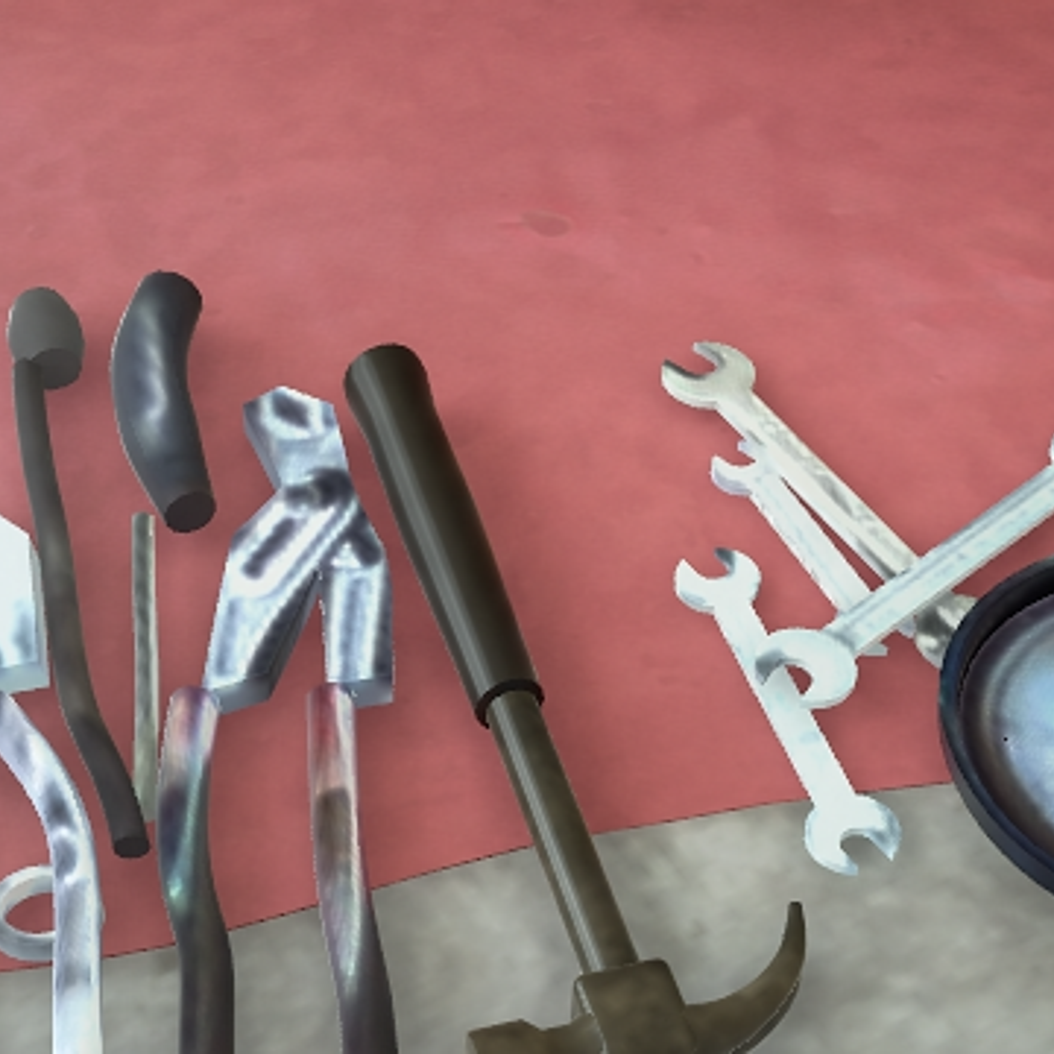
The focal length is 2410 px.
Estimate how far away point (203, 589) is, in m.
0.692
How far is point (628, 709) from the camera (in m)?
0.646
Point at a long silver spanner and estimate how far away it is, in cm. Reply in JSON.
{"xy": [862, 528], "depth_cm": 67.7}
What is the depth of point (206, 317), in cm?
77.9
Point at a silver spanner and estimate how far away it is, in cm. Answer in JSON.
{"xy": [1040, 496], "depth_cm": 68.0}
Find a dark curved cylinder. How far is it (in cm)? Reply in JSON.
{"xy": [147, 346], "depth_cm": 73.4}
